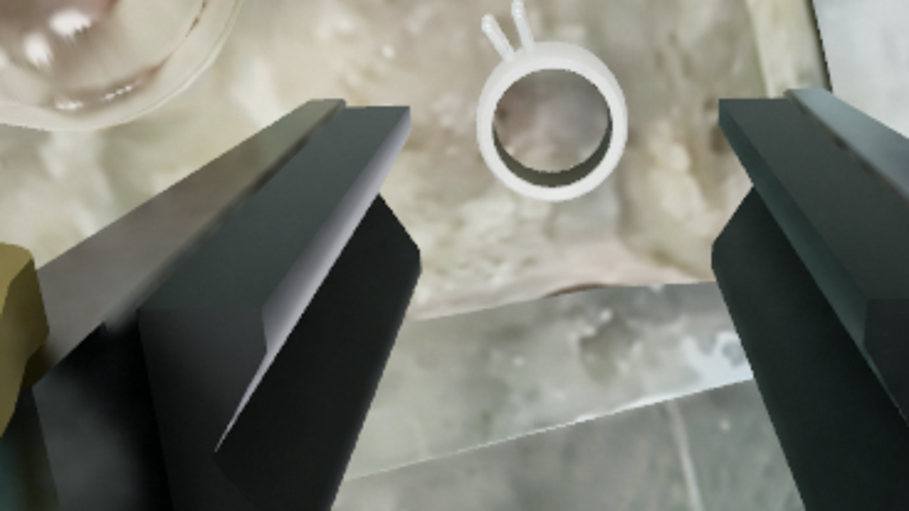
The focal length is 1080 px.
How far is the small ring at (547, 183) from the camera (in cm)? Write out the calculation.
Actual size: about 2.1 cm
Opposite edges: (479, 101), (624, 101)
Size in pixels = 624 - 479 = 145 px
Distance from the camera = focal length * actual size / size in pixels = 1080 * 2.1 / 145 = 15.6 cm
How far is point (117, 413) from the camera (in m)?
0.061
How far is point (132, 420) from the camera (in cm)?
6.3
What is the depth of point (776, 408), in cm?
9.0
